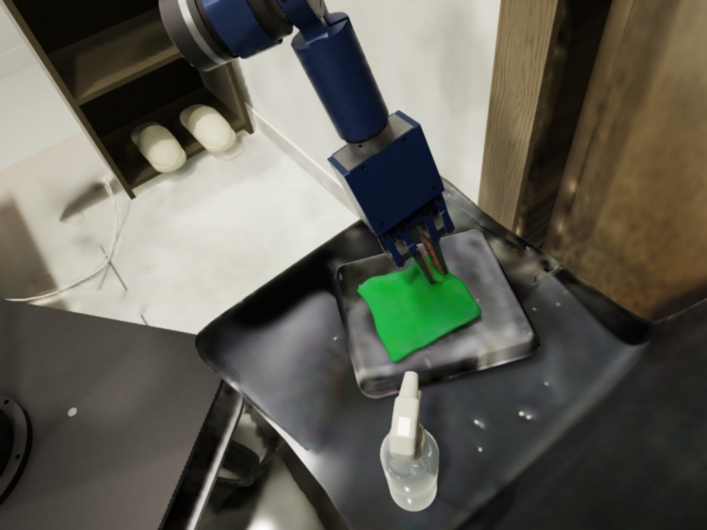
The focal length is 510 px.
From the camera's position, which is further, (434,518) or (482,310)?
(482,310)

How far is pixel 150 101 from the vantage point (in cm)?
168.3

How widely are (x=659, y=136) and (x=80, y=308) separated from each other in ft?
4.211

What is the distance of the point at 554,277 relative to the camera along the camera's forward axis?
64.9cm

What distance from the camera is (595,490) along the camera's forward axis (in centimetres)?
34.6

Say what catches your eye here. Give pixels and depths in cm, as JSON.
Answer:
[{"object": "green cloth", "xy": [440, 308], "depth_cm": 58.5}]

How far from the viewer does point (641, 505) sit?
284 millimetres

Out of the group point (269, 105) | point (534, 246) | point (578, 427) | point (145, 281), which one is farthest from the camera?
point (269, 105)

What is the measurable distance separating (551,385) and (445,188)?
32.5 centimetres

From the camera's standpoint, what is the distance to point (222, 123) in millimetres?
1538

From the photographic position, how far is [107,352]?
75.1 cm

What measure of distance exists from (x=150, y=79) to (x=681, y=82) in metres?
1.518

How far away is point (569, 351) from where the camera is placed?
23.79 inches

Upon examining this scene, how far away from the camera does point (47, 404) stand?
711 mm

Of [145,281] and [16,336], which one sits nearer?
[16,336]

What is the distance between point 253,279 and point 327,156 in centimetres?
37.1

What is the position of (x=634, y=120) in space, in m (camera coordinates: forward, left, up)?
(0.648, -0.354, 0.182)

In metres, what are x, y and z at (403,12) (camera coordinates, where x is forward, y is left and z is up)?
(0.779, -0.076, 0.382)
